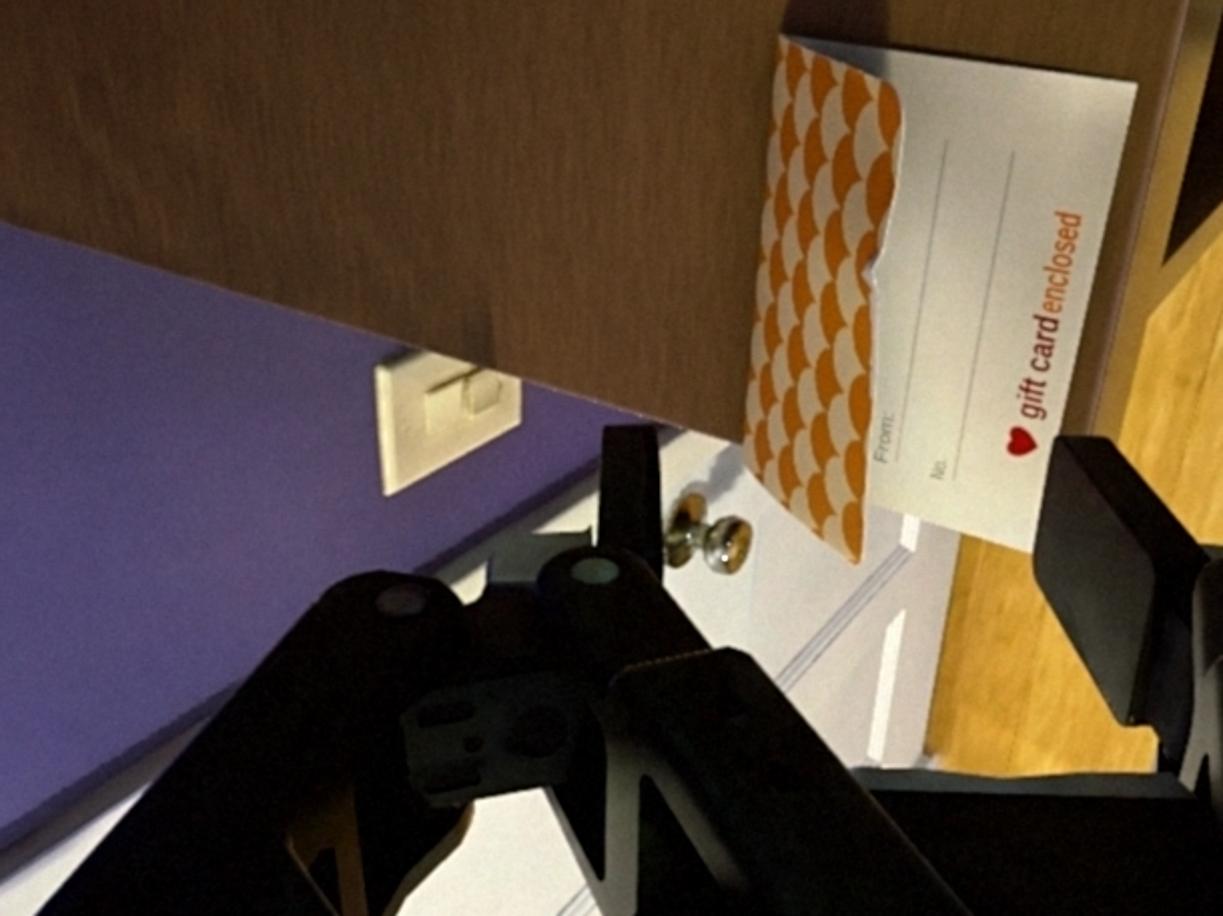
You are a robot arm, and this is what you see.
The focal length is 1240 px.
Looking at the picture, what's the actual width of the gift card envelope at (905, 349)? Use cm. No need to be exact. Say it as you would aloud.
seven centimetres

